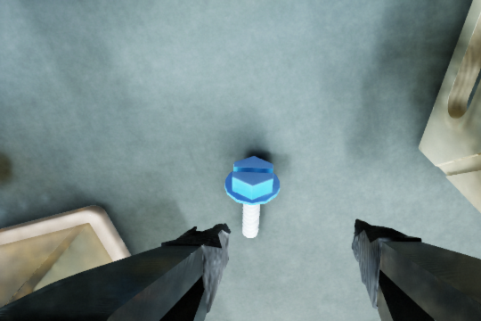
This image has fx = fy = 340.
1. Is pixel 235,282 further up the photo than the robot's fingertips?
no
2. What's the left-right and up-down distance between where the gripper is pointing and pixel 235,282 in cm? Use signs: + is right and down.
[-4.1, 11.3]
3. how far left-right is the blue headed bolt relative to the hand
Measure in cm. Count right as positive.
-2.0
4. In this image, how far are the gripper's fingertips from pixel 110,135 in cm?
14.6
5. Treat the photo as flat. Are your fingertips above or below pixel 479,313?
above
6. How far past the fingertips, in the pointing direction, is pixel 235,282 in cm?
10.0
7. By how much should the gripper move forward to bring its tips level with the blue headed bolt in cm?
6.3
